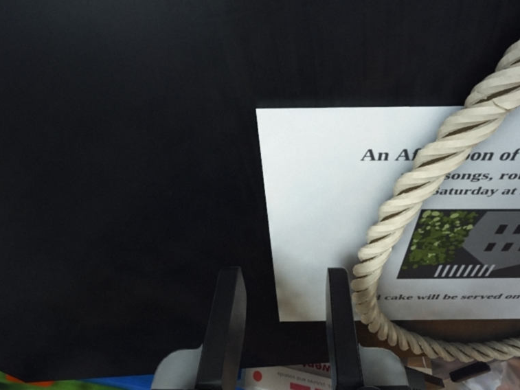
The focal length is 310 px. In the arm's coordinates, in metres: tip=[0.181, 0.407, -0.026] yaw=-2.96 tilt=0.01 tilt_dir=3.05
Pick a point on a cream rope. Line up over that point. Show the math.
Cream rope: pixel (485, 104)
Spot straight below the gripper: (286, 246)
Offset right in the picture ~ 0.052 m
Offset up in the picture ~ 0.067 m
Picture right, in the arm's axes = (cos(yaw), sin(yaw)) = (cos(-2.96), sin(-2.96)) = (-0.984, -0.181)
Picture up, in the arm's axes = (-sin(yaw), cos(yaw)) = (0.181, -0.984)
Move = offset right * picture right + offset up * picture up = 0.052 * (-0.984, -0.181) + 0.067 * (0.181, -0.984) = (-0.039, -0.075) m
Target = tip + move = (0.181, 0.407) + (-0.039, -0.075) = (0.142, 0.332) m
Distance to move = sqrt((-0.039)**2 + (-0.075)**2) = 0.085 m
Lined up to begin with (within 0.02 m)? 0.085 >= 0.02, so no
